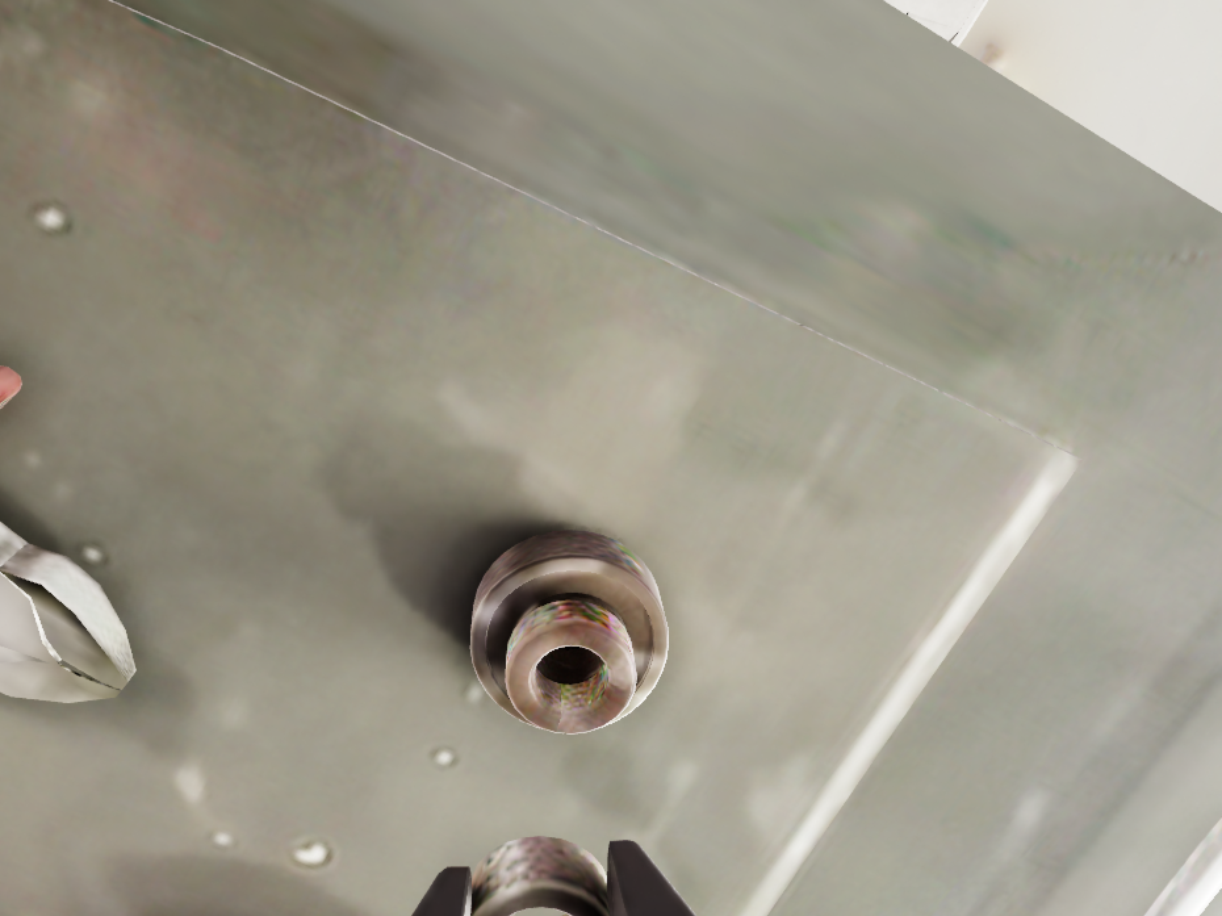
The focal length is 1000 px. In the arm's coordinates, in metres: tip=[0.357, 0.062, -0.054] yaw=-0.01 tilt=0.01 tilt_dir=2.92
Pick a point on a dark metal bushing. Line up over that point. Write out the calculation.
Dark metal bushing: pixel (611, 698)
Where the gripper would land: (537, 707)
Gap right in the picture ≈ 0.011 m
Gap up in the picture ≈ 0.001 m
Picture right, in the arm's axes = (cos(yaw), sin(yaw)) = (cos(-0.01), sin(-0.01)) = (1.000, -0.010)
Picture up, in the arm's axes = (-sin(yaw), cos(yaw)) = (0.010, 1.000)
Move = gap right × picture right + gap up × picture up = 0.011 × (1.000, -0.010) + 0.001 × (0.010, 1.000) = (0.011, 0.001) m
Target = tip + move = (0.357, 0.062) + (0.011, 0.001) = (0.368, 0.063) m
Distance to move = √(0.011² + 0.001²) = 0.011 m
Lined up before the move (within 0.02 m)? 0.011 < 0.02, so yes
